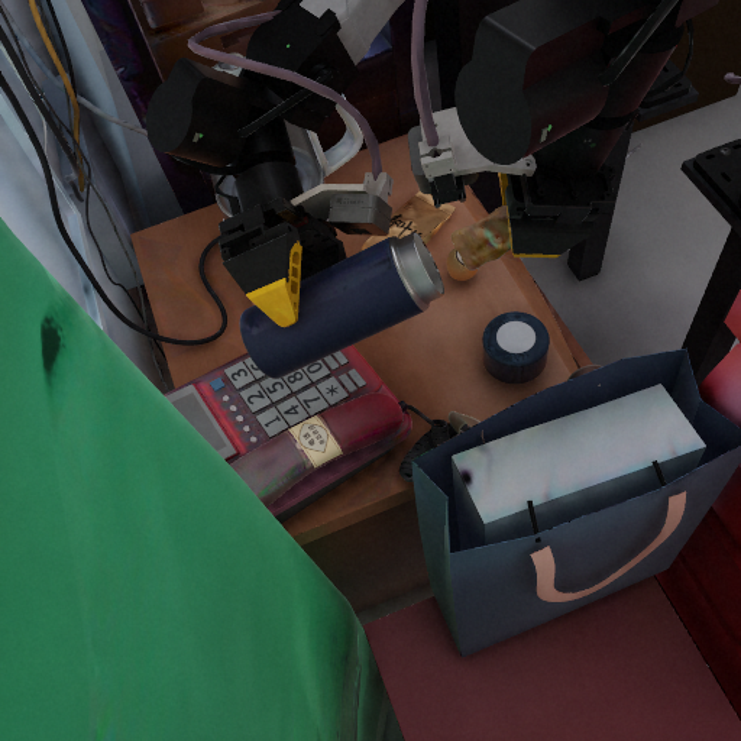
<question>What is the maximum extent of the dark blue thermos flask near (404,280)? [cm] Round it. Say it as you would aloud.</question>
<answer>seventeen centimetres</answer>
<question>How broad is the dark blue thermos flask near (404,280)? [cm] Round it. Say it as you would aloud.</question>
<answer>six centimetres</answer>
